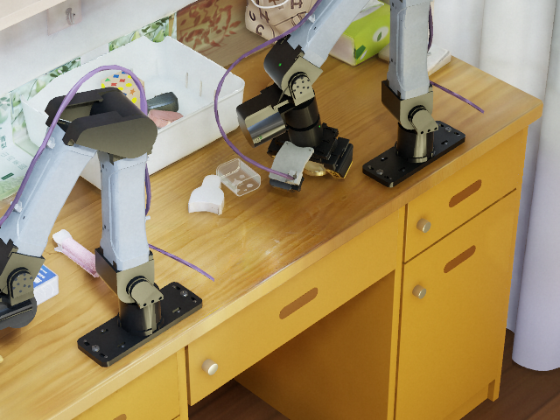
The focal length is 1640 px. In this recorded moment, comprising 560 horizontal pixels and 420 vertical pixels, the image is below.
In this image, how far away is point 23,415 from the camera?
2.33 meters

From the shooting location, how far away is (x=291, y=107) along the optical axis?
2609 millimetres

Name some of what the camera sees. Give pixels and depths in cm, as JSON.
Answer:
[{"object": "pink hair roller", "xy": [88, 264], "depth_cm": 256.1}, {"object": "clear plastic container", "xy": [234, 171], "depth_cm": 274.2}, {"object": "white holder", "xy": [202, 194], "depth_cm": 270.8}]

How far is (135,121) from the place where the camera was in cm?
219.3

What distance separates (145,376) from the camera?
2478 millimetres

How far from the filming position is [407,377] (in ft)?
10.10

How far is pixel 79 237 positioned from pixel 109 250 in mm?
315

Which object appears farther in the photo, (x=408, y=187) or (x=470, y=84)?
(x=470, y=84)

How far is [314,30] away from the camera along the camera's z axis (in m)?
2.55

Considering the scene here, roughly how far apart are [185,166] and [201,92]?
0.20 meters

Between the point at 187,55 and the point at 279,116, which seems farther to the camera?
the point at 187,55

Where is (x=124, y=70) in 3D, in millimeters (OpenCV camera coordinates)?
(-211, -189, 2225)

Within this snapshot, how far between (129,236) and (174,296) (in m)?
0.22

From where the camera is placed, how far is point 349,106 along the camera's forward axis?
9.667 ft

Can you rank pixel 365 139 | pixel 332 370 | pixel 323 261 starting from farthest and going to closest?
pixel 332 370 → pixel 365 139 → pixel 323 261

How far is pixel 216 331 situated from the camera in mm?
2559

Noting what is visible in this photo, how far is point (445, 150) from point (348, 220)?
0.25 metres

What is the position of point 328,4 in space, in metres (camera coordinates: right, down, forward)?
(0.075, -0.318, 2.543)
